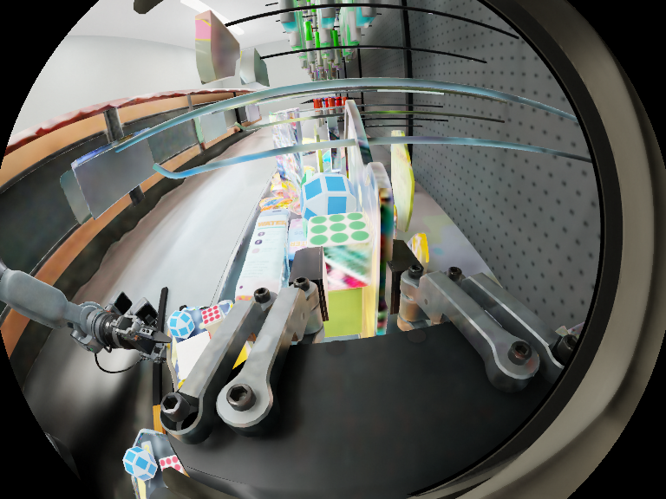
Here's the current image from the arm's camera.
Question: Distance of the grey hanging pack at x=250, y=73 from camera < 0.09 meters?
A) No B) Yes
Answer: A)

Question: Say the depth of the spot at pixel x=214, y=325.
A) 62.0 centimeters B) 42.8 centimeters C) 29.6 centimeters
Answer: C)

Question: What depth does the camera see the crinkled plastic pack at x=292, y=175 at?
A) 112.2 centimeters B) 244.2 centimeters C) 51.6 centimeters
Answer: C)

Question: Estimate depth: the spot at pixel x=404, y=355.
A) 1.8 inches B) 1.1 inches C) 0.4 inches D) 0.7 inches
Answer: A)

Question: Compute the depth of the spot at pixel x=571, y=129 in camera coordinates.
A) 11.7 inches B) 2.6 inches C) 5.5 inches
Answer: C)

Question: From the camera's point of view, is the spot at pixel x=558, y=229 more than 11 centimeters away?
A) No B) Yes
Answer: B)

